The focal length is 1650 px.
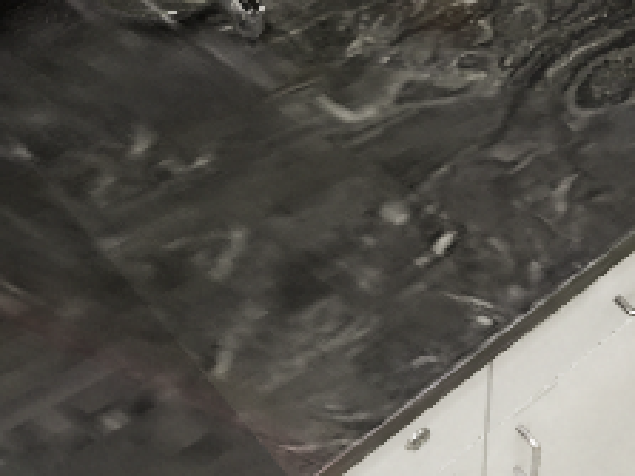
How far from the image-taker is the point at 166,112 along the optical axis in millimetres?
1419

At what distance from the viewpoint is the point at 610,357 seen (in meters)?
1.56

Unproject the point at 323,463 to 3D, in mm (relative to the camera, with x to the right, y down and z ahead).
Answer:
(4, 169, 1252)

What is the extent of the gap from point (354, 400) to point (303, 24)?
1.192ft

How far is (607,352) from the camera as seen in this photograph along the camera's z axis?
5.062ft

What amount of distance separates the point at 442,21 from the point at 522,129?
0.432 feet

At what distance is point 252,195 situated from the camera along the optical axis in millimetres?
1372

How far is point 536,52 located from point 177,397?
0.43 metres

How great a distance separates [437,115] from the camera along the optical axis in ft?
4.58

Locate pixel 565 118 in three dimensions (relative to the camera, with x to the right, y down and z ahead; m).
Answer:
(0.208, -0.100, 1.387)

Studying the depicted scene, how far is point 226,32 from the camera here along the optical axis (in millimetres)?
1456

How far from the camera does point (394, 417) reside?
1.27 m

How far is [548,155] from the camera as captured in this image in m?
1.37

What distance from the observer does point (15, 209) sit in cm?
138.1

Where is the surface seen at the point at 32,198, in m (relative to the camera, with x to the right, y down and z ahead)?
(-0.240, -0.034, 1.386)

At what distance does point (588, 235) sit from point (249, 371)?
0.29m
